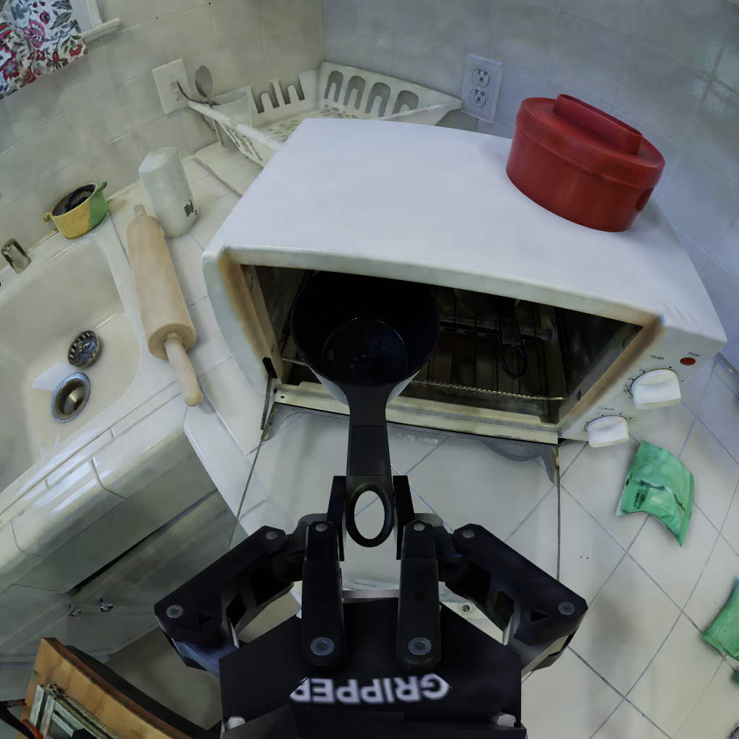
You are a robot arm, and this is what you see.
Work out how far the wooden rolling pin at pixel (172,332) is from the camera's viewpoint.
The camera is separated from the wooden rolling pin at pixel (172,332) by 37.9 cm.
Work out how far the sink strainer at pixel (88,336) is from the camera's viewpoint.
The camera is separated from the sink strainer at pixel (88,336) by 66.6 cm.
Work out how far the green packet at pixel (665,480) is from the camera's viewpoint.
The camera is separated from the green packet at pixel (665,480) by 30.2 cm.
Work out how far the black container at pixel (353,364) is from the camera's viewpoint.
The camera is separated from the black container at pixel (353,364) by 25.5 cm.
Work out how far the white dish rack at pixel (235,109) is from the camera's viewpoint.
The camera is separated from the white dish rack at pixel (235,109) by 59.9 cm.
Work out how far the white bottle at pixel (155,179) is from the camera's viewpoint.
The camera is separated from the white bottle at pixel (155,179) by 44.0 cm.
